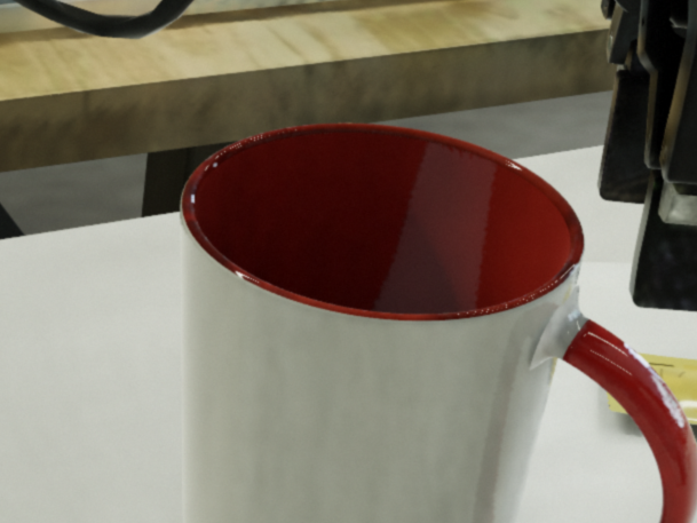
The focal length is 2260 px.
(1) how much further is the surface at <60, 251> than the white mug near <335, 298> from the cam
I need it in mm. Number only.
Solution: 139
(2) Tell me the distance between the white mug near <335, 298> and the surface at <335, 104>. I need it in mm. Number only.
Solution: 639
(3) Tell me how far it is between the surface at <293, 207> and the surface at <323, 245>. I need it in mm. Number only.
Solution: 14
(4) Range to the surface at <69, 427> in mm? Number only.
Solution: 610
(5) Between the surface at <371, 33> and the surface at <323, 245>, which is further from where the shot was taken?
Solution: surface at <371, 33>
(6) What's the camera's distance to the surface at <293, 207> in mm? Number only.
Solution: 539
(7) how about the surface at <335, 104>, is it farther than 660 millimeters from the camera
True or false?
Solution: True.
